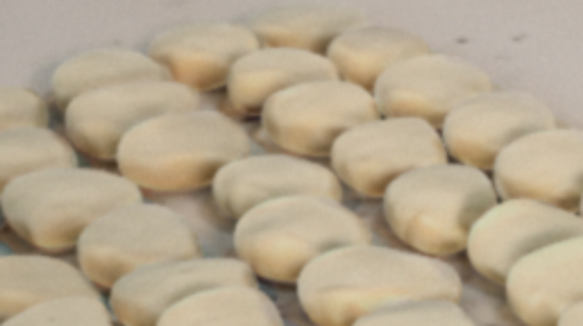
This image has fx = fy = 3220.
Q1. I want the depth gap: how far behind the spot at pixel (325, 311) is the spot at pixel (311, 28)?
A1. 0.9 feet

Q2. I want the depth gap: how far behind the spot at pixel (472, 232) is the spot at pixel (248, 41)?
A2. 0.7 feet

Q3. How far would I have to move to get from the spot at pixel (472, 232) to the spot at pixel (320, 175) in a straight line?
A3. 0.3 feet

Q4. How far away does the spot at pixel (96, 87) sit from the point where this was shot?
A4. 5.0 feet

